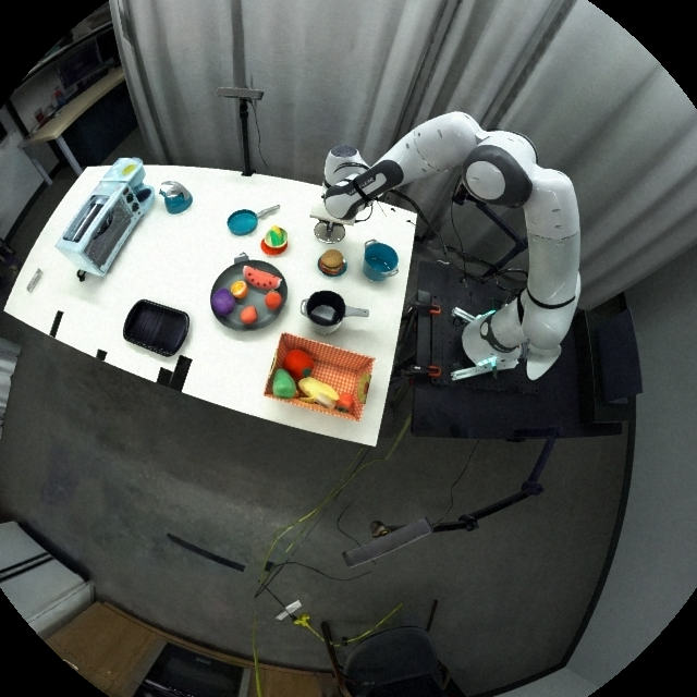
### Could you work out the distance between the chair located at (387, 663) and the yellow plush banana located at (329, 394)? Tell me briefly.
About 1448 mm.

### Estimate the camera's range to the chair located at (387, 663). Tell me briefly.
814 mm, roughly.

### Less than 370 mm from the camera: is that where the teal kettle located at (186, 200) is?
No

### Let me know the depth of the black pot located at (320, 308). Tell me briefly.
I'd estimate 910 mm.

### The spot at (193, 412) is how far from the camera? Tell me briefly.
Maybe 1448 mm.

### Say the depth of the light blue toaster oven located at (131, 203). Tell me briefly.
787 mm, roughly.

